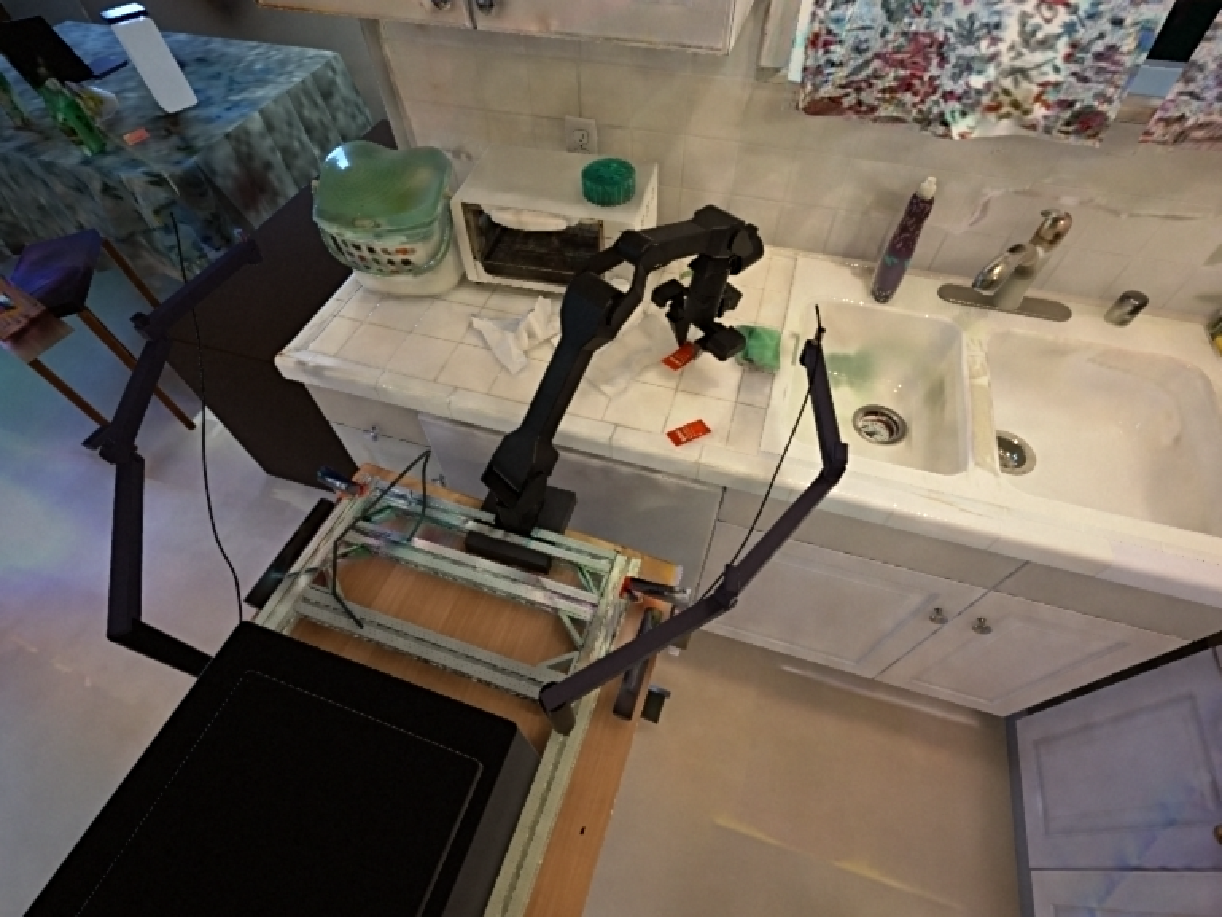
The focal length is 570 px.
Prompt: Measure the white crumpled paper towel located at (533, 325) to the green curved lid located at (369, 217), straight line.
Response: Around 35.0 cm

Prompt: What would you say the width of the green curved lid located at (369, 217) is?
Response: Around 24.9 cm

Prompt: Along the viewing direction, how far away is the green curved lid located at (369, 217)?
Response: Around 105.0 cm

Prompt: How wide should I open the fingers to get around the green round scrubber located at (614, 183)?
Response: Around 9.8 cm

